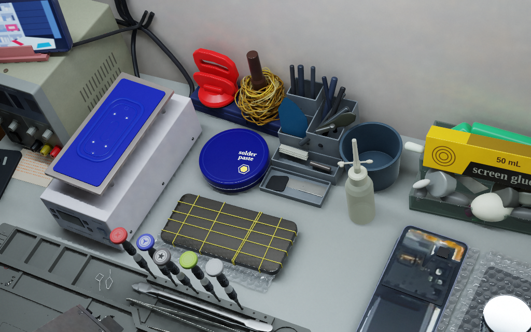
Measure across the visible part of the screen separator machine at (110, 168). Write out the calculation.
Actual size ≈ 22.0 cm
Edges: (70, 230), (165, 87)
Size in the image = √((165 - 70)² + (230 - 87)²) = 172 px
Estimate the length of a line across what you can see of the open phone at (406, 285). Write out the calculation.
Actual size ≈ 8.0 cm
Edges: (381, 275), (448, 302)
Size in the image = √((448 - 381)² + (302 - 275)²) = 72 px
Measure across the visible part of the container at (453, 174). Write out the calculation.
Actual size ≈ 11.7 cm
Edges: (461, 220), (481, 123)
Size in the image = √((481 - 461)² + (220 - 123)²) = 99 px
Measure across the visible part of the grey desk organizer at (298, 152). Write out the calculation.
Actual size ≈ 15.4 cm
Edges: (296, 201), (327, 83)
Size in the image = √((327 - 296)² + (201 - 83)²) = 122 px
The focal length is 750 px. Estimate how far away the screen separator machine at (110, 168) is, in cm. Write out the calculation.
Depth = focal length · actual size / size in the image = 750 · 22.0 / 172 = 95.9 cm
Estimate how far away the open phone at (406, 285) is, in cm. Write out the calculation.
Depth = focal length · actual size / size in the image = 750 · 8.0 / 72 = 83.3 cm
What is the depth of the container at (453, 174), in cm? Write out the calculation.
Depth = focal length · actual size / size in the image = 750 · 11.7 / 99 = 88.6 cm
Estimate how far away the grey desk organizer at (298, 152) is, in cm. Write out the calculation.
Depth = focal length · actual size / size in the image = 750 · 15.4 / 122 = 94.7 cm
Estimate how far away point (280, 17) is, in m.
0.916
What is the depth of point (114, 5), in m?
1.042
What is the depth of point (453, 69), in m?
0.859
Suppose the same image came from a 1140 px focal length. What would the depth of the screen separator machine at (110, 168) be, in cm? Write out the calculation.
Depth = focal length · actual size / size in the image = 1140 · 22.0 / 172 = 145.8 cm
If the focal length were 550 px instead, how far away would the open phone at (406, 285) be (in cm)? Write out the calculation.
Depth = focal length · actual size / size in the image = 550 · 8.0 / 72 = 61.1 cm
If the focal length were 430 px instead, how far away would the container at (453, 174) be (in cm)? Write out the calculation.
Depth = focal length · actual size / size in the image = 430 · 11.7 / 99 = 50.8 cm
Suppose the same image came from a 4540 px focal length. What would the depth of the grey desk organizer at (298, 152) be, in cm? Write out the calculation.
Depth = focal length · actual size / size in the image = 4540 · 15.4 / 122 = 573.1 cm
